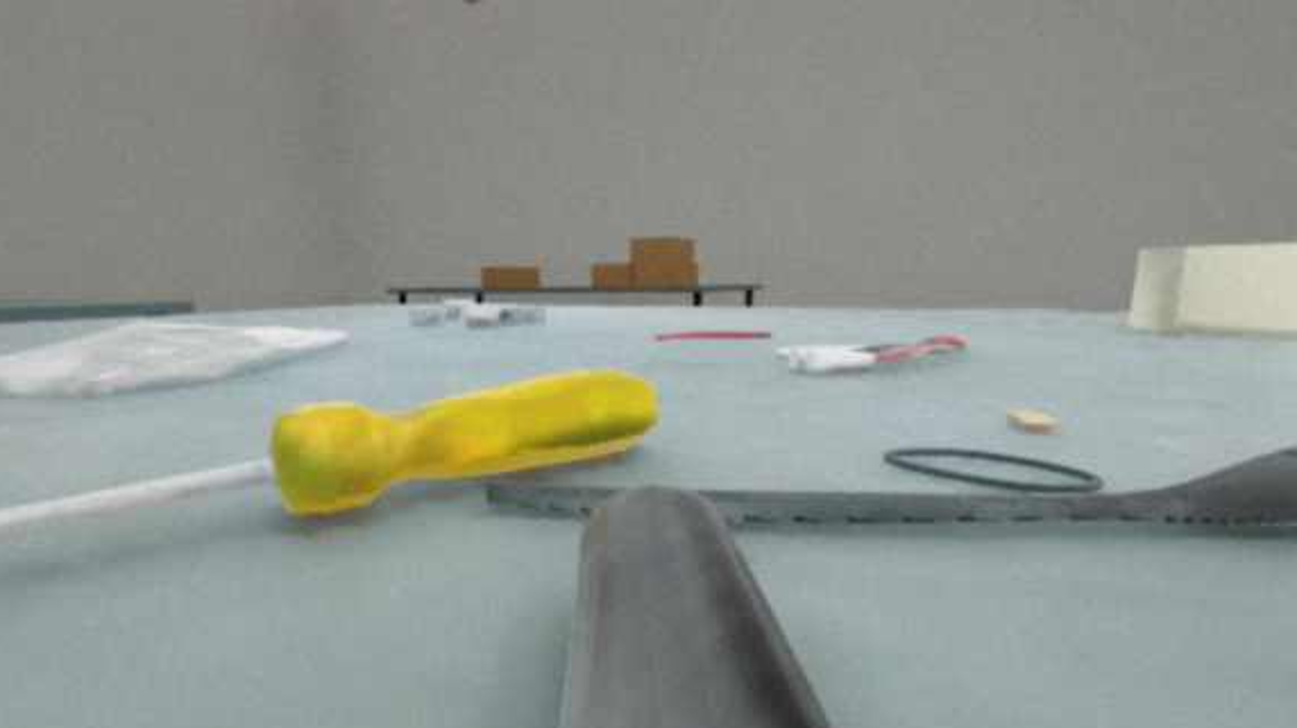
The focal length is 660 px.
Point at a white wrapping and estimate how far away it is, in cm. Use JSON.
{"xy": [109, 366], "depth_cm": 24.8}
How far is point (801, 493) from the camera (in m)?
0.098
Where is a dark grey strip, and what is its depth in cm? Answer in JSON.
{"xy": [1211, 497], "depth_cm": 9.3}
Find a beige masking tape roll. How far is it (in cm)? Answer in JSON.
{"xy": [1184, 305], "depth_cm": 40.3}
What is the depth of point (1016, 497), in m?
0.096
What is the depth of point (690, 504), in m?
0.065
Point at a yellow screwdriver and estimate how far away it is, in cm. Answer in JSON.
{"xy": [338, 475], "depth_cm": 9.7}
